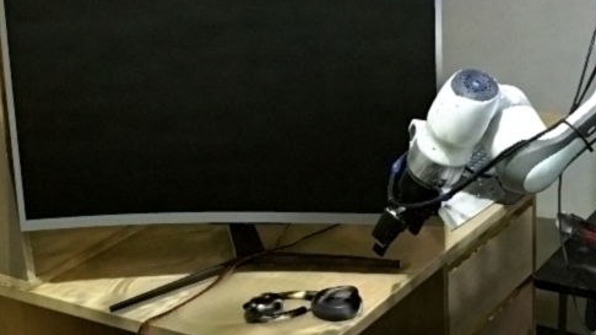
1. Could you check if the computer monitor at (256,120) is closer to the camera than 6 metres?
yes
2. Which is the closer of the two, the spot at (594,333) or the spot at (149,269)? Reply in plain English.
I'd say the spot at (149,269).
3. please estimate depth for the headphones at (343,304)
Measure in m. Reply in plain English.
About 2.24 metres.
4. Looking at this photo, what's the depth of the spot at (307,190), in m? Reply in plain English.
The depth is 2.32 metres.
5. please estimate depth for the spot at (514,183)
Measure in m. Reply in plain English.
I'd estimate 1.99 metres.
